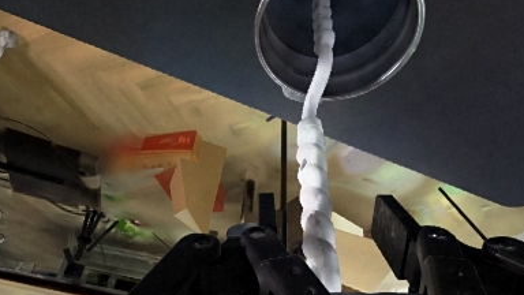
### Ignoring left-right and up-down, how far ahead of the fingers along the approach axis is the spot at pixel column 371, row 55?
7.7 centimetres ahead.

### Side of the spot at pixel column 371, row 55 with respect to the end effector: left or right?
The spot at pixel column 371, row 55? right.

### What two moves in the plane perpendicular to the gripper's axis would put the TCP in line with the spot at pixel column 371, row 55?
Aligning the claw with the spot at pixel column 371, row 55 in the gripper's frame takes 3.7 centimetres to the right and 6.7 centimetres up.

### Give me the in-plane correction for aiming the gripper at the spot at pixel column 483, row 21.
Roughly 22.1 centimetres to the right and 9.8 centimetres up.

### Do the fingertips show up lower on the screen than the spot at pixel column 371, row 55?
Yes.

